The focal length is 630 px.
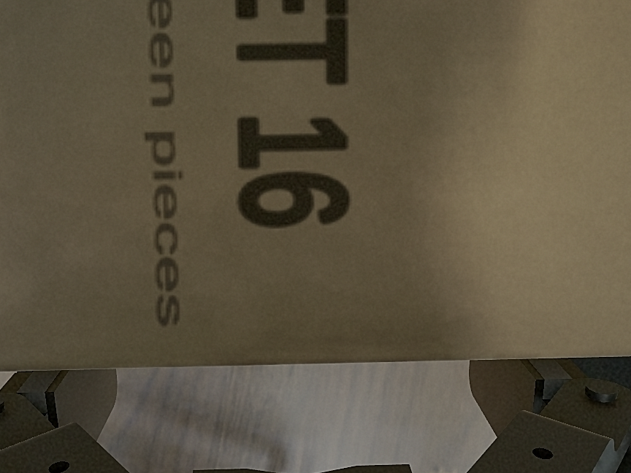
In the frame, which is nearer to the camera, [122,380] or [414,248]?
[414,248]

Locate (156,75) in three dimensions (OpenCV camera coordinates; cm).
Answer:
(-2.6, -2.6, 10.1)

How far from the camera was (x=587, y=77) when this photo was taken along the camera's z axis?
0.104 meters

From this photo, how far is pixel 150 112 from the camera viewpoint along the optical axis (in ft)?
0.332

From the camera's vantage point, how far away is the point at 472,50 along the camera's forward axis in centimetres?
10.3

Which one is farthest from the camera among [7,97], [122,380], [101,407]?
[122,380]

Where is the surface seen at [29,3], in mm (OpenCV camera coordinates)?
(-45, -37, 99)

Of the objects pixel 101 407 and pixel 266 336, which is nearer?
pixel 266 336

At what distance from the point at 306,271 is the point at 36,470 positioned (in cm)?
4.9

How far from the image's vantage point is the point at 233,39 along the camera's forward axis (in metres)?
0.101

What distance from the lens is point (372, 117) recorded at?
0.338ft

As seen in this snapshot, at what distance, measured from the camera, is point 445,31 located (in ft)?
0.337

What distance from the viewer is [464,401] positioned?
0.289 metres

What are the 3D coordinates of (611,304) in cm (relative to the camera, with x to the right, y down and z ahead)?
(5.0, 1.1, 10.7)

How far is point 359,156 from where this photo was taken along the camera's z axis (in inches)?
4.06

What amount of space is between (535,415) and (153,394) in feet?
0.728

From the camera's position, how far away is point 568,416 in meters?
0.099

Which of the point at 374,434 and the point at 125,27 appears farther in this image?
the point at 374,434

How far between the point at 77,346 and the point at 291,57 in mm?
59

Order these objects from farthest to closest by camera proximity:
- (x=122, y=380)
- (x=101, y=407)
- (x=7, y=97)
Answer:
(x=122, y=380)
(x=101, y=407)
(x=7, y=97)

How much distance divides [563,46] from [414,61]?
0.024 meters

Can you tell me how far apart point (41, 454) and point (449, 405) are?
0.235 metres
